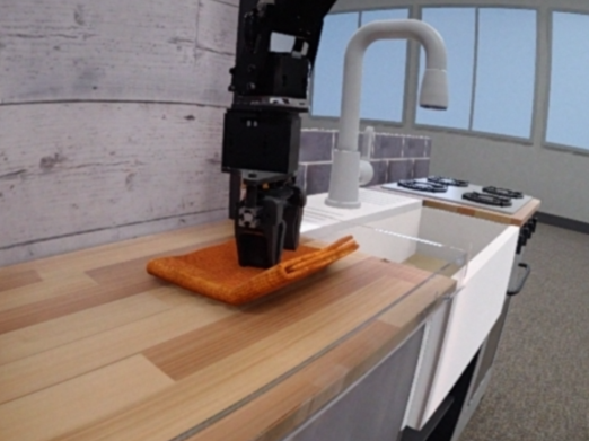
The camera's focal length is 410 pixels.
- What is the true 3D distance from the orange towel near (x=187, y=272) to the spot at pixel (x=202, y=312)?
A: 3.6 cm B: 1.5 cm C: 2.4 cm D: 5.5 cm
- A: 3.6 cm
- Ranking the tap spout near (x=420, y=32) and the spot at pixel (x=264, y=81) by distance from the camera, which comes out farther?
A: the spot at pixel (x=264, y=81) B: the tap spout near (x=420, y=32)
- B: the tap spout near (x=420, y=32)
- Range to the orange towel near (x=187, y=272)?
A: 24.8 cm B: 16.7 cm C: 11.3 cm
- A: 24.8 cm
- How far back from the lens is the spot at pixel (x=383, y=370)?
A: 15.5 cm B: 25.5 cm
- B: 25.5 cm
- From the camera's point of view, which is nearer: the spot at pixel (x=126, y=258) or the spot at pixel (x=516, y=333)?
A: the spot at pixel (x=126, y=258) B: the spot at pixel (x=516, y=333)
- A: the spot at pixel (x=126, y=258)
